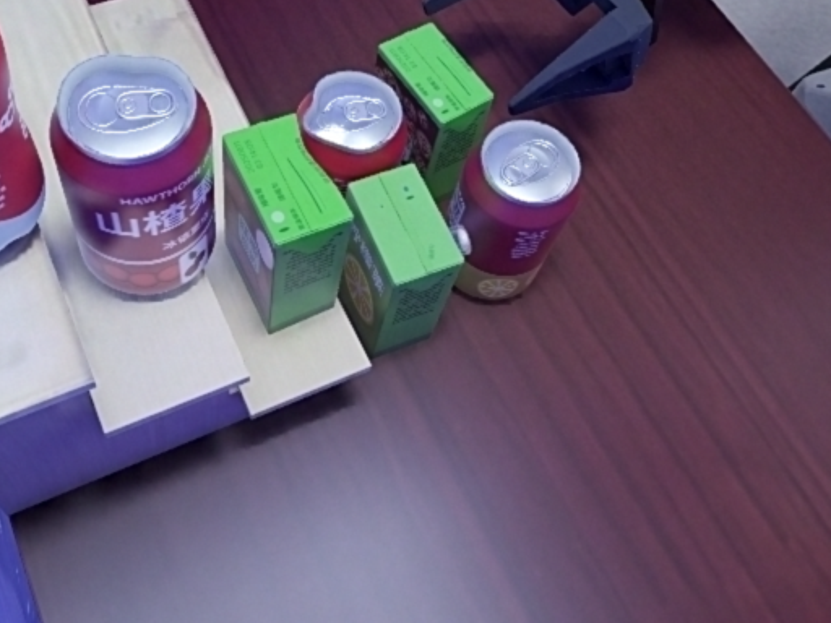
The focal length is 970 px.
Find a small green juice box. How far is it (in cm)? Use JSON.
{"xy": [406, 289], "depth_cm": 50.2}
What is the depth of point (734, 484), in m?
0.560
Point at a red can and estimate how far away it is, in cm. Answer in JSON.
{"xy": [153, 111], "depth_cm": 38.3}
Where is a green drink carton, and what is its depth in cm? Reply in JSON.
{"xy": [263, 213], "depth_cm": 43.8}
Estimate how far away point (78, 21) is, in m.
0.548
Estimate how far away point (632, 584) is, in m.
0.527
